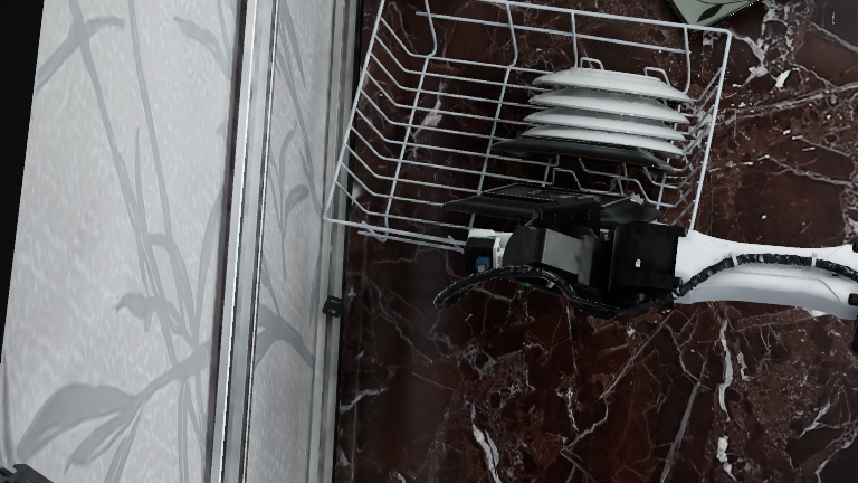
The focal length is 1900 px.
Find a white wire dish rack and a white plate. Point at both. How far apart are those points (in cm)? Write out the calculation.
White wire dish rack: at (426, 2), depth ≈ 242.8 cm
White plate: at (626, 104), depth ≈ 224.8 cm
Gap across the image ≈ 27.7 cm
Depth gap = 242.8 - 224.8 = 18.0 cm
Distance = √(gap across the image² + depth gap²) = √(27.7² + 18.0²) = 33.0 cm
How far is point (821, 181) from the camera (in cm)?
234.7
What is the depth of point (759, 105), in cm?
239.9
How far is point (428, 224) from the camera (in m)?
2.422
